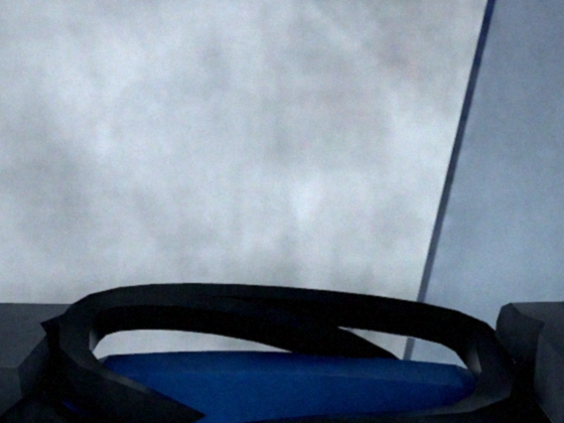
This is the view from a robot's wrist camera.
Question: Is the spot at pixel <132, 219> less than 1.9in from the camera? True or false?
Answer: False.

Question: Does the camera see the spot at pixel <263, 412> at a greater distance than the spot at pixel <177, 95>? True or false?
Answer: False.

Question: What is the depth value of the spot at pixel <46, 82>? Roughly is fine.
Answer: 4in.

Question: Checking: how far is the spot at pixel <558, 214> from my camera right now? Roughly is fine.
Answer: 5in.

Question: I'd like the distance from the camera to the spot at pixel <467, 20>. Roughly is fine.
Answer: 4in.

Question: Measure how far the spot at pixel <247, 144> and the spot at pixel <467, 20> are from each other. Roughly is fine.
Answer: 2in.

